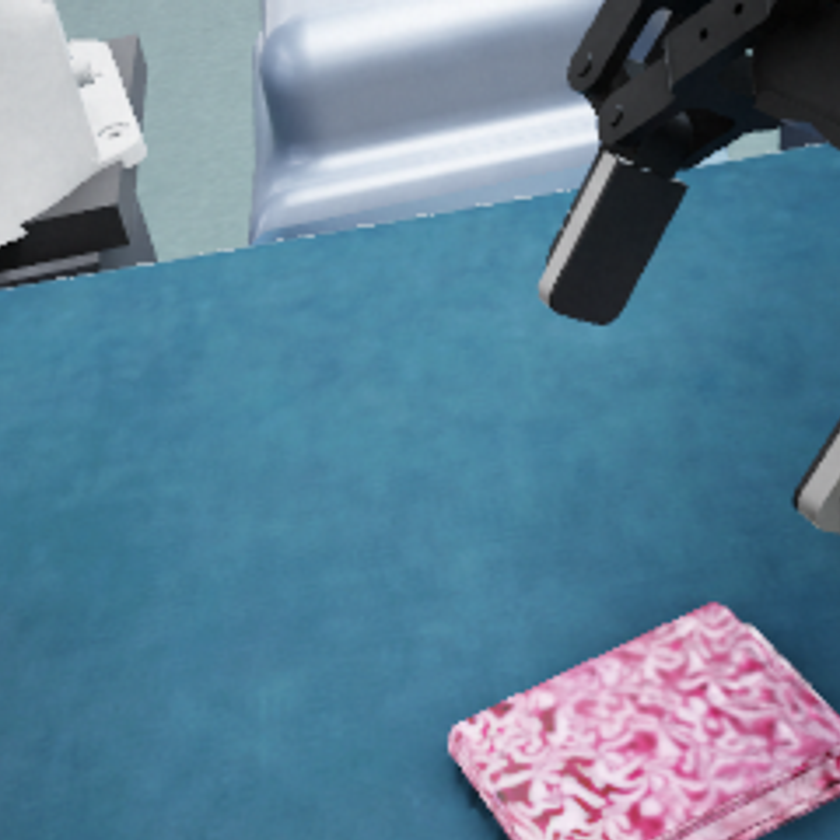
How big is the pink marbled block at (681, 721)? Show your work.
Actual size ≈ 8.8 cm
Opposite edges: (497, 819), (783, 668)
Apparent size = √((783 − 497)² + (819 − 668)²) = 323 px
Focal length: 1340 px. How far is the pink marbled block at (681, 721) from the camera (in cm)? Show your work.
Depth = focal length × actual size ÷ apparent size = 1340 × 8.8 ÷ 323 = 36.5 cm
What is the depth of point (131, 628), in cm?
43.6
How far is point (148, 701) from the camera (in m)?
0.41
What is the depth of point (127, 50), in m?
0.75
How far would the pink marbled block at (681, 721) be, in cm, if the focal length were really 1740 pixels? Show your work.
Depth = focal length × actual size ÷ apparent size = 1740 × 8.8 ÷ 323 = 47.4 cm
